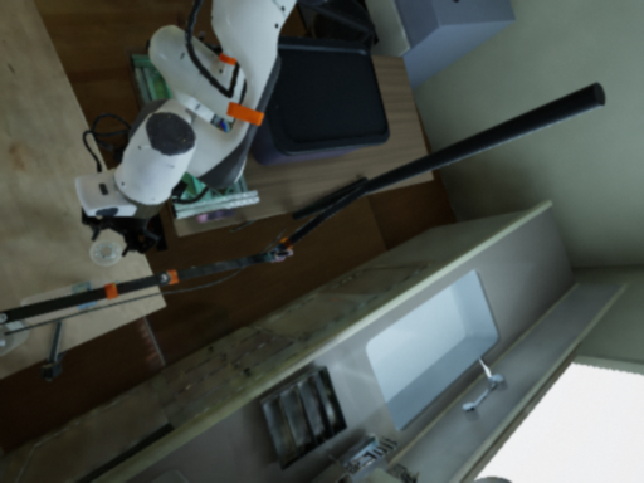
closer to viewer the grey caddy located at (298, 420) vs the kitchen furniture located at (170, 372): the grey caddy
the point at (460, 317) distance to camera: 1.8 m
estimated 3D distance, the point at (541, 268) to the kitchen furniture located at (170, 372): 1.9 m
